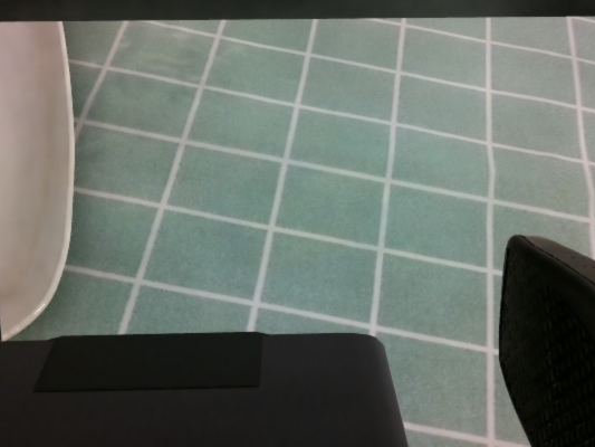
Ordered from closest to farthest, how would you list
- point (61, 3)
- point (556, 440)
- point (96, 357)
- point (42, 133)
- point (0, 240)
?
point (61, 3) → point (96, 357) → point (556, 440) → point (0, 240) → point (42, 133)

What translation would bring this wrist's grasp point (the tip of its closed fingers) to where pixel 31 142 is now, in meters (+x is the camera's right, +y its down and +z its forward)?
(-0.105, -0.046, 0.209)

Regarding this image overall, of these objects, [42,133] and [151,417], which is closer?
[151,417]

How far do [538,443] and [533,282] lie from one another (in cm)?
2.3

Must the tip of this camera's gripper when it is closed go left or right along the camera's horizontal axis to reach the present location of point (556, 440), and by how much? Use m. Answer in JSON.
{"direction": "right", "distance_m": 0.045}

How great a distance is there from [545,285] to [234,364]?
8.2cm

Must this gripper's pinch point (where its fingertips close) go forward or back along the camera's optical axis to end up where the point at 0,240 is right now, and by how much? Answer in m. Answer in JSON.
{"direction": "forward", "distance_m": 0.177}

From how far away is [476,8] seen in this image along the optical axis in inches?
0.82

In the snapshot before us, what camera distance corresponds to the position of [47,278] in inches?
11.30

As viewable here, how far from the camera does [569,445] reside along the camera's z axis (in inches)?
4.20

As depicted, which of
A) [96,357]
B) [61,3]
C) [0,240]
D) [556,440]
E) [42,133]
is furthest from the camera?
[42,133]

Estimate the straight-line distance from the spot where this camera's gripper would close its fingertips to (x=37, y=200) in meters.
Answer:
0.211

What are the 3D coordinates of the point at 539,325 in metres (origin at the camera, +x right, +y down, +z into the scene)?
(0.036, 0.015, 0.120)

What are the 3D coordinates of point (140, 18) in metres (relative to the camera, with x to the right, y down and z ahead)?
(-0.004, -0.005, 0.022)

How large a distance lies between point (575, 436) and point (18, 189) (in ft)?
0.909

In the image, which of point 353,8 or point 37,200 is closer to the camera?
point 353,8

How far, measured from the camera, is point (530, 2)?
0.020m

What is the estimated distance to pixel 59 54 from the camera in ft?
1.196

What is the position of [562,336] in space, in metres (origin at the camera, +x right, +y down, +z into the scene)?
(0.036, 0.015, 0.109)

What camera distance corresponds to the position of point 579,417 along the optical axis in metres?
0.103

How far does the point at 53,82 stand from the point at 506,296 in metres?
0.279

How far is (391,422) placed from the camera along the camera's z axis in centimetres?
3.8

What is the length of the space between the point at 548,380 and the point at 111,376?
86mm

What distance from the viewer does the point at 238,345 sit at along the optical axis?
1.75 inches

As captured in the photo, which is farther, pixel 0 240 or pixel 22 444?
pixel 0 240

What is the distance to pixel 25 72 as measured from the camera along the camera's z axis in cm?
37.1

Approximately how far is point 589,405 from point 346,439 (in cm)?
7.2
